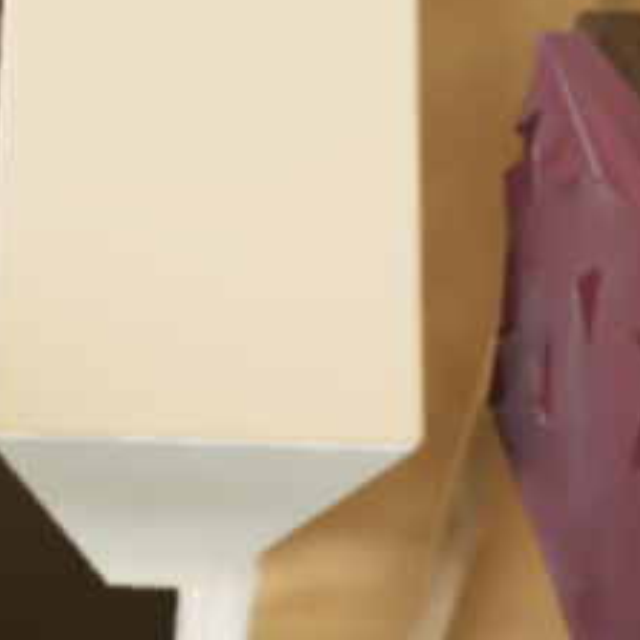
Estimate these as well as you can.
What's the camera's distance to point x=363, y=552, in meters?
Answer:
I'd estimate 0.158 meters.
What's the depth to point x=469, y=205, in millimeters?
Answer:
Roughly 118 millimeters from the viewpoint.
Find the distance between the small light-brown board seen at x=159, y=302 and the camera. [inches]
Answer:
The depth is 2.4 inches.
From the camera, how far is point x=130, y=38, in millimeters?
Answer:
Close to 64 millimeters.
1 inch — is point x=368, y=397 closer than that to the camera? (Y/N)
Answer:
N
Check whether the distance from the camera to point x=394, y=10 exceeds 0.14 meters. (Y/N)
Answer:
N
